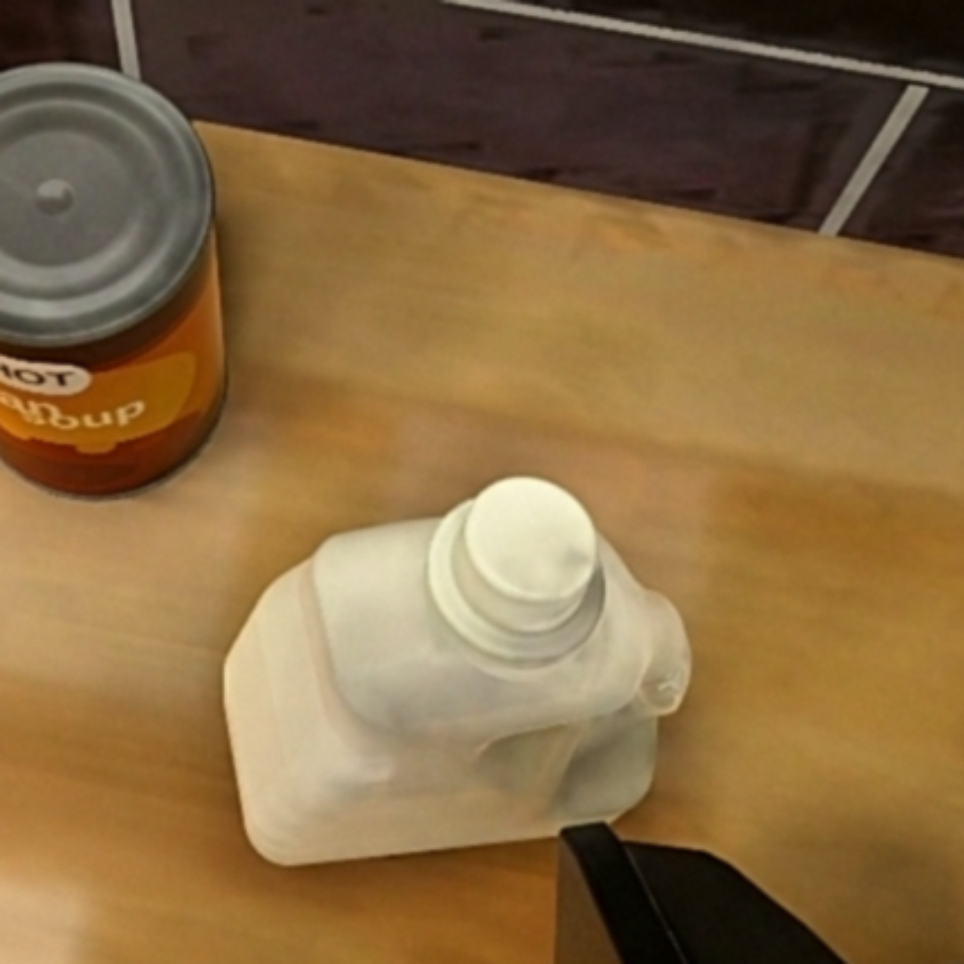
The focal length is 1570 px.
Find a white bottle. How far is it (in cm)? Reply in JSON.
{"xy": [350, 707], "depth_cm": 18.2}
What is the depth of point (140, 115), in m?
0.218
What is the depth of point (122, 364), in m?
0.218
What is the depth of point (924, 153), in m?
0.253
